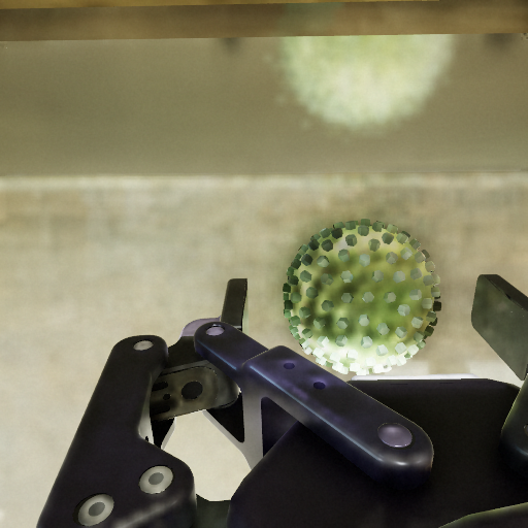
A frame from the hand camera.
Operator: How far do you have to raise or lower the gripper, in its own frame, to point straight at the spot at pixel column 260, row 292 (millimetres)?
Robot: 12 down
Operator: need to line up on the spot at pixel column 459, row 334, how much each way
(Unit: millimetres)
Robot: 53 right and 30 down
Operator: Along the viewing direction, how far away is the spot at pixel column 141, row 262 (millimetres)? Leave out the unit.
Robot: 193
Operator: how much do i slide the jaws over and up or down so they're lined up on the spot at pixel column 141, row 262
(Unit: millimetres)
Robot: 94 left and 1 up
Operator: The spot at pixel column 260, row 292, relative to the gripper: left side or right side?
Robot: left
